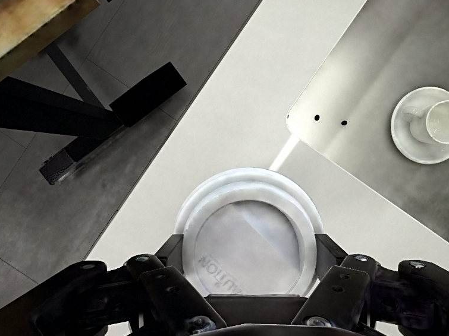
(1) How much space is there between your fingertips and the white teacup @ (438, 118)? Answer in inches.
Solution: around 16.8 in
